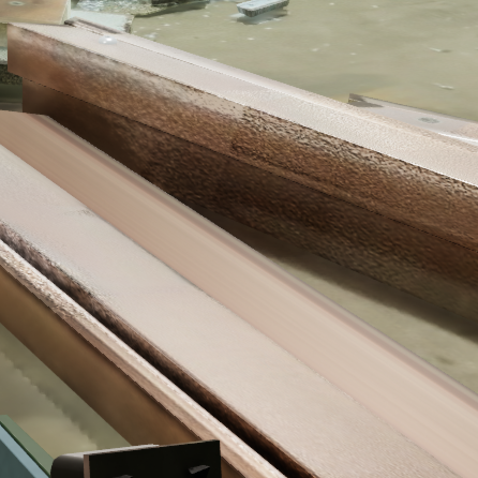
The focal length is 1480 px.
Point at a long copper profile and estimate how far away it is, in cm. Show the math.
Position in the image: (278, 164)
Opposite edges: (339, 264), (400, 121)
Size in the image = sqrt((400 - 339)^2 + (264 - 121)^2) = 155 px
Real size ≈ 6.2 cm
Distance = focal length * real size / size in the image = 1480 * 6.2 / 155 = 59.2 cm
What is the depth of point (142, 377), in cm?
43.0
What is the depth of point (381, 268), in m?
0.546
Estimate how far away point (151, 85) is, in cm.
61.1
